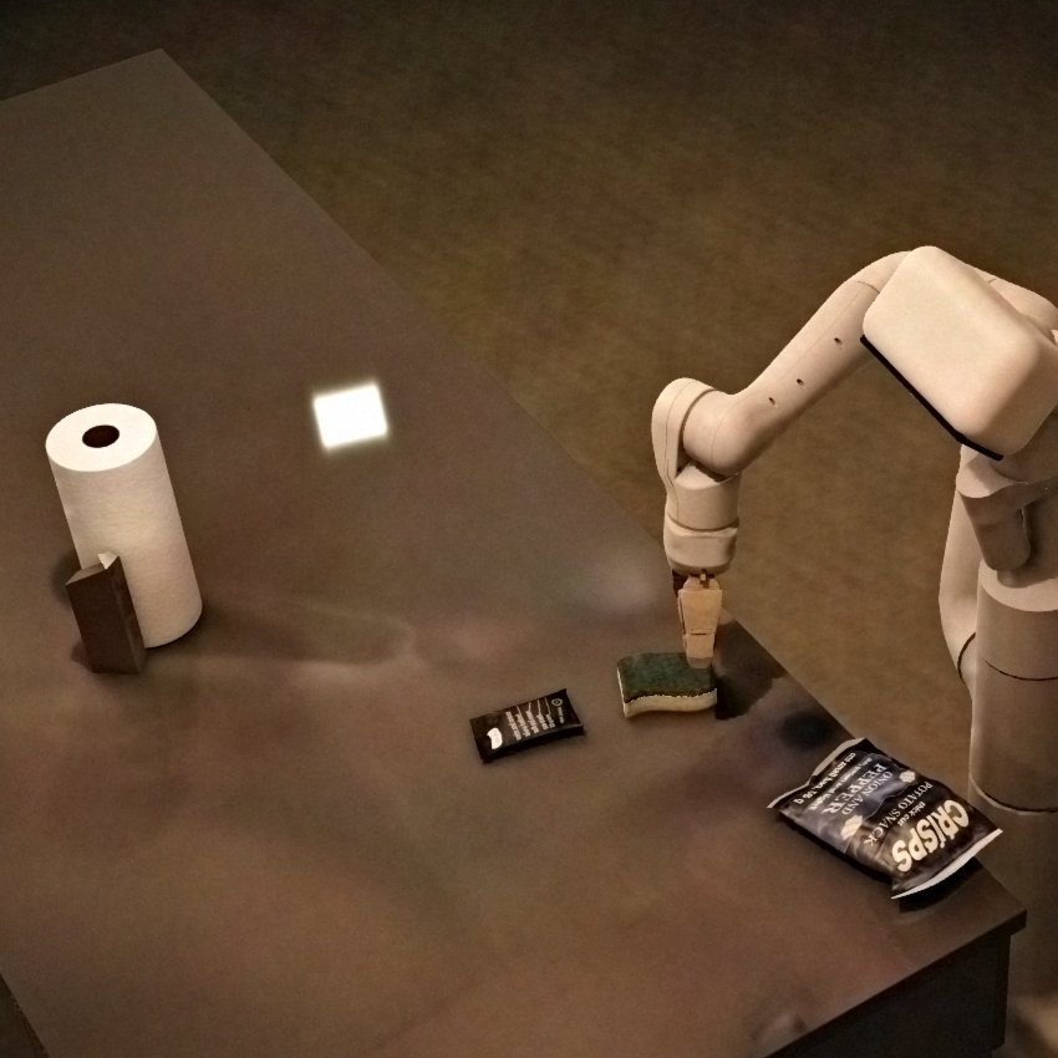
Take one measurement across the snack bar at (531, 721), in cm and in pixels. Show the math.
Real span ≈ 11.7 cm
Edges: (475, 739), (573, 708)
Apparent span = sqrt((573 - 475)^2 + (739 - 708)^2) = 103 px
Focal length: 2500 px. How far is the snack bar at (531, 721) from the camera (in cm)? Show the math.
Depth = focal length * real span / apparent span = 2500 * 11.7 / 103 = 284.0 cm
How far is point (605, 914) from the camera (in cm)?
262.9
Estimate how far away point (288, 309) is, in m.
3.43
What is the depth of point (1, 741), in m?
2.84
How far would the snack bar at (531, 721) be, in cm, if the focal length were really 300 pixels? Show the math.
Depth = focal length * real span / apparent span = 300 * 11.7 / 103 = 34.1 cm
